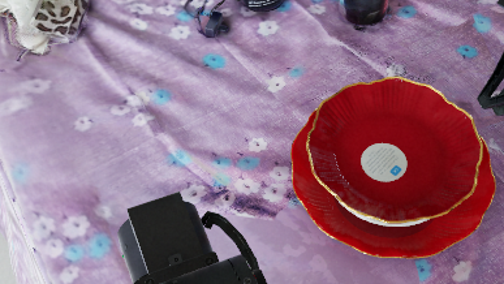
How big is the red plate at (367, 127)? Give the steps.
Actual size ≈ 17.2 cm
Edge pixels: (312, 124), (477, 176)
Size in pixels = √((477 − 312)² + (176 − 124)²) = 173 px
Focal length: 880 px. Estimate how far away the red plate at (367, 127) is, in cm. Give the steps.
Depth = focal length × actual size ÷ size in pixels = 880 × 17.2 ÷ 173 = 87.5 cm
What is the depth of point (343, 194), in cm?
87.2
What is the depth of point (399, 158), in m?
0.910
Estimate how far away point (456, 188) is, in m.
0.873
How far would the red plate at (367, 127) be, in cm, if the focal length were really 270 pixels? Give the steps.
Depth = focal length × actual size ÷ size in pixels = 270 × 17.2 ÷ 173 = 26.8 cm
